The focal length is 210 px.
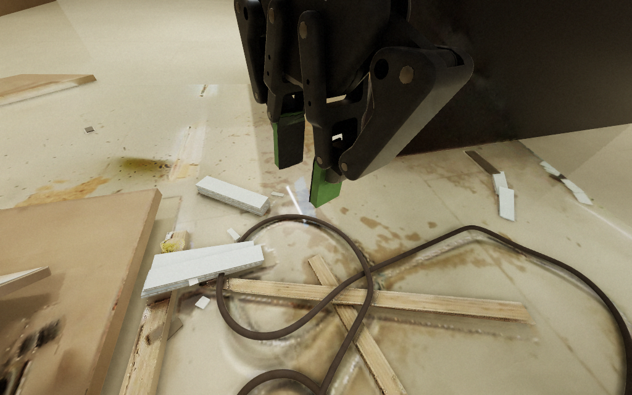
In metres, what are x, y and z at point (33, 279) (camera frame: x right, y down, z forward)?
(-0.268, 0.078, 0.200)

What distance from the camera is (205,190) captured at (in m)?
0.368

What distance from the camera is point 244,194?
0.360 m

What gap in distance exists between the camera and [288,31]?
10.1cm

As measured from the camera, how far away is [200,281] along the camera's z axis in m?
0.265

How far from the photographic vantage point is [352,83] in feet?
0.320

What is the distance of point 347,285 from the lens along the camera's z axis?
0.877 ft

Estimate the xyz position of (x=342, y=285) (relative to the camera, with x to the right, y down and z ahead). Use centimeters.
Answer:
(3.3, 11.1, 26.5)

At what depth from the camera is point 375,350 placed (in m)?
0.231

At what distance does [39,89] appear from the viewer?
0.605 m

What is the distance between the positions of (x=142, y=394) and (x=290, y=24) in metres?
0.315

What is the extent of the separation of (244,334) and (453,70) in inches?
10.53

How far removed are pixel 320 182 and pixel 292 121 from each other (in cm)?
5.3

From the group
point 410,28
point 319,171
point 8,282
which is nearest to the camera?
point 410,28

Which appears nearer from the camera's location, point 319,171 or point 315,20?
point 315,20

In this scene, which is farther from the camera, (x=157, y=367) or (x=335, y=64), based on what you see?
(x=157, y=367)

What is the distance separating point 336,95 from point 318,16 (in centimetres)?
3.0
